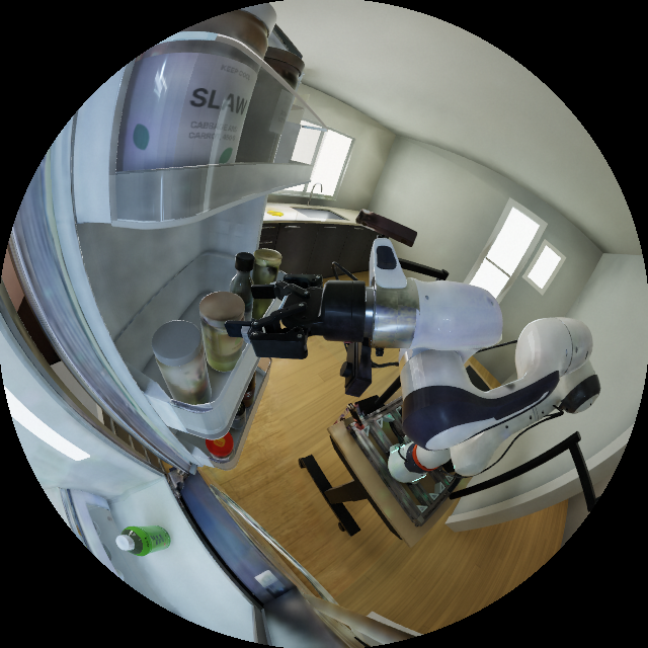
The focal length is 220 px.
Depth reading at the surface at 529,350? 23.9 cm.
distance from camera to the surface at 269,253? 38.8 cm.
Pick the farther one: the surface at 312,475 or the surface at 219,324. The surface at 312,475.
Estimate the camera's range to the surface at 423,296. 22.4 cm.
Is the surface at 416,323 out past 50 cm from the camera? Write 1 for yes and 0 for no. 0
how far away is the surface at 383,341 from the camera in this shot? 24.0 cm.
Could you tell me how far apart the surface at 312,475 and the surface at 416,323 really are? 127.1 cm.
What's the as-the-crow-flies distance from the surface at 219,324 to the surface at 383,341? 20.5 cm.
